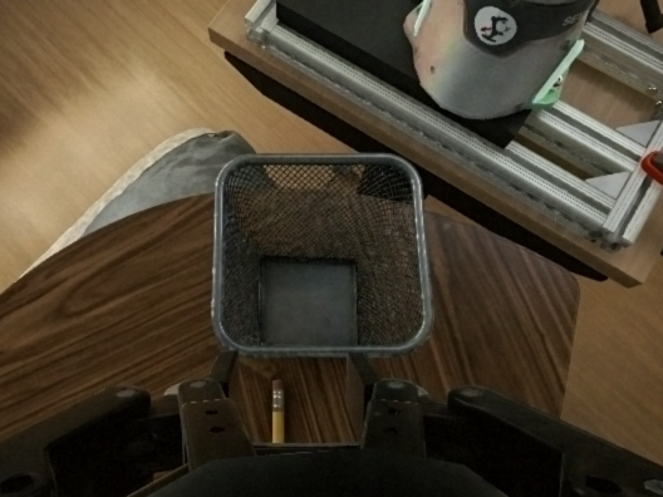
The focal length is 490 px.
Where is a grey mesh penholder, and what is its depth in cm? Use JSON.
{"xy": [310, 296], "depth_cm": 33.0}
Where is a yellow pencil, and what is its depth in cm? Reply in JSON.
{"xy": [279, 390], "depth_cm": 31.1}
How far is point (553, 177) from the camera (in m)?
0.54
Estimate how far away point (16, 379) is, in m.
0.32
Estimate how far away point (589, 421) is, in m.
1.25
